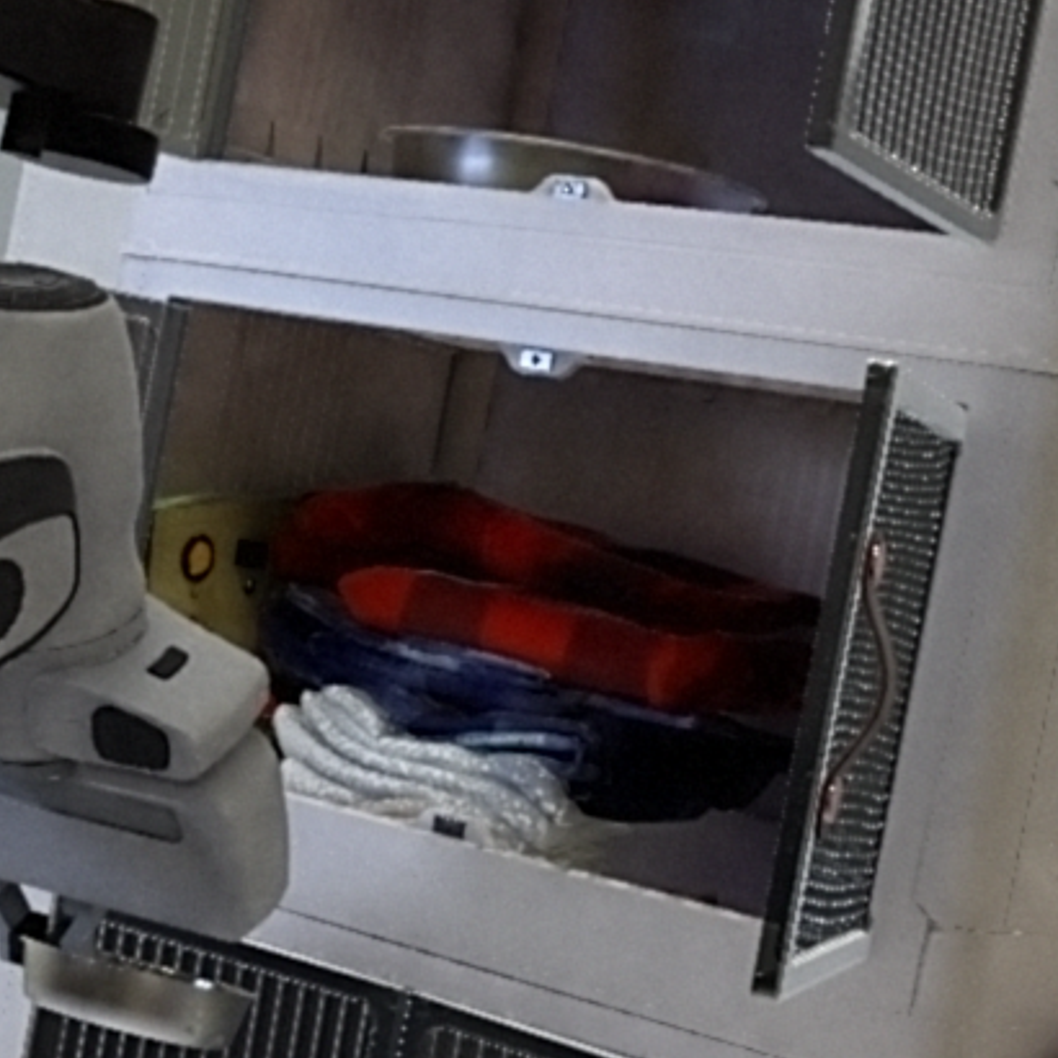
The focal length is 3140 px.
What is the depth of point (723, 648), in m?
1.318
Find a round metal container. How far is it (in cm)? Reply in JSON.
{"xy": [127, 981], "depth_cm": 119.0}
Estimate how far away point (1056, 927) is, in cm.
117.1
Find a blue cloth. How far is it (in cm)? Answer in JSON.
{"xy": [646, 785], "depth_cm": 136.2}
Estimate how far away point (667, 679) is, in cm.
132.3
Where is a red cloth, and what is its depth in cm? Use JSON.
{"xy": [347, 527], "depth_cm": 142.8}
